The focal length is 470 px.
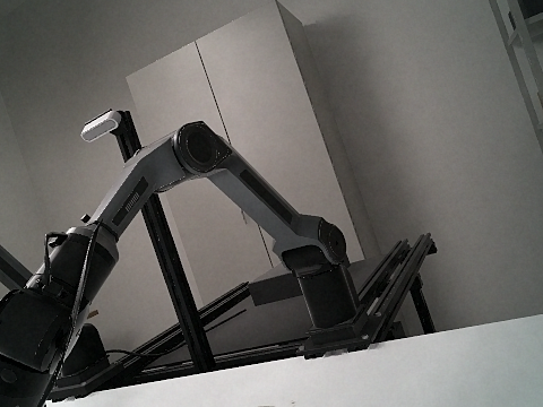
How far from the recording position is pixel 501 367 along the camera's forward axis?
0.507 meters

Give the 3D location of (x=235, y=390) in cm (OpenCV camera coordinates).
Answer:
(-5.3, 27.8, 70.4)

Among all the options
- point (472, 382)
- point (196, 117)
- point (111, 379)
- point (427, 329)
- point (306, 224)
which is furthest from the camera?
point (196, 117)

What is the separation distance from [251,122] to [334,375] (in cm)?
178.7

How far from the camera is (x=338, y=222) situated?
7.252ft

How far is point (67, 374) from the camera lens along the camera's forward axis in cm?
98.1

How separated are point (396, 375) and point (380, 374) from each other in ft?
0.079

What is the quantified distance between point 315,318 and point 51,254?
43.0 cm

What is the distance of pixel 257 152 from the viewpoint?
90.84 inches

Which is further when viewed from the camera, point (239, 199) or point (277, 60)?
point (277, 60)

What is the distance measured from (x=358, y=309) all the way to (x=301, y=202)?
1504mm

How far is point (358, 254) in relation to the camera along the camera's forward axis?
7.209 ft

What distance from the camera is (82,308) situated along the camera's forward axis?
1.342 ft

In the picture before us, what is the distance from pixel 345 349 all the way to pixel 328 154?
1.553 m

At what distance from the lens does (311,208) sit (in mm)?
2247

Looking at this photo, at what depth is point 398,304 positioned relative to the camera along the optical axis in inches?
35.89

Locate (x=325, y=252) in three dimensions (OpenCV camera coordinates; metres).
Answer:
(0.080, 0.073, 0.708)

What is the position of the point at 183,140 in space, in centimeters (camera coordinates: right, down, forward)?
(-9.9, -7.1, 53.1)

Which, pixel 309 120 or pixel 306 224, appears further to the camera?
pixel 309 120

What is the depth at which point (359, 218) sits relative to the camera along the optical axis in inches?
92.54

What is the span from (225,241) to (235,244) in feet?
0.191

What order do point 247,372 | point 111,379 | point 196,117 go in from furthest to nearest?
point 196,117 > point 111,379 > point 247,372

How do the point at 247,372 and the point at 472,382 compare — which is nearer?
the point at 472,382
